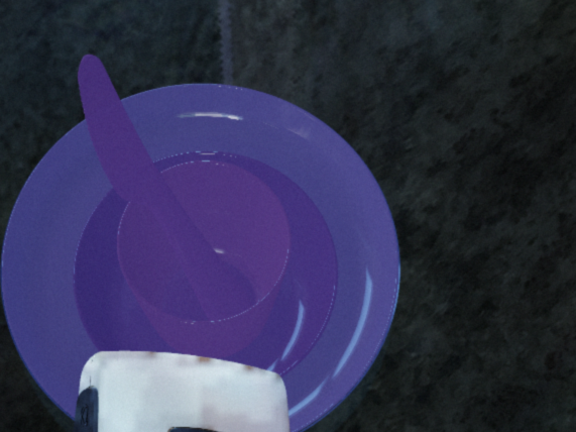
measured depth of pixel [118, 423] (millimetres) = 754
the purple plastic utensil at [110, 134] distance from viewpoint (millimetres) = 1065
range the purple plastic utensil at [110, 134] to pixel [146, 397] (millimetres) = 318
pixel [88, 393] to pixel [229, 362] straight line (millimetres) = 47
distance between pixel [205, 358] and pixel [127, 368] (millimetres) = 28
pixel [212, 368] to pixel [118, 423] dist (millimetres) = 39
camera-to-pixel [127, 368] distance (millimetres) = 764
